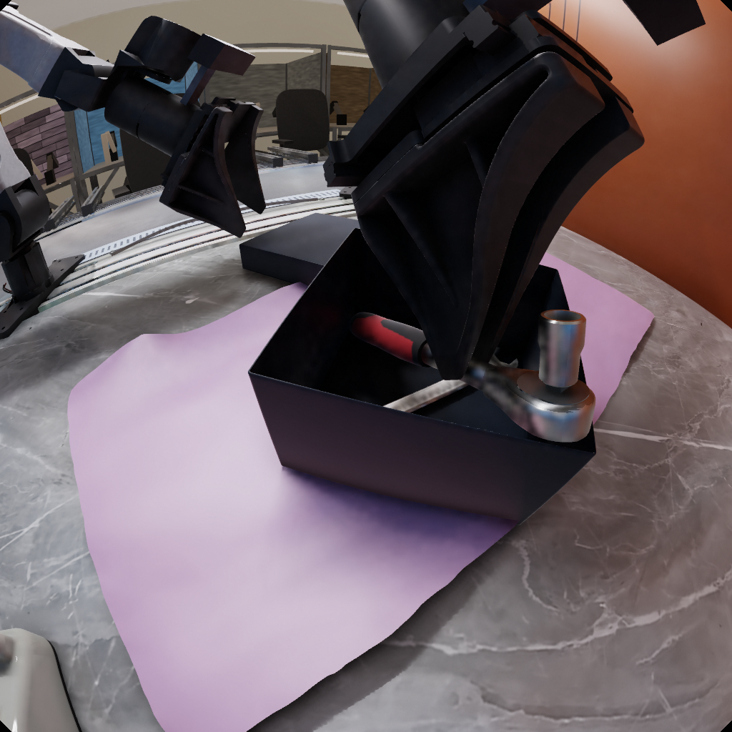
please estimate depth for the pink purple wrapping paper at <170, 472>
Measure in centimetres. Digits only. 16.1
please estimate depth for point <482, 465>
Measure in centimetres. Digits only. 11.9
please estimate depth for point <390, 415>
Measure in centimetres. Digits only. 11.3
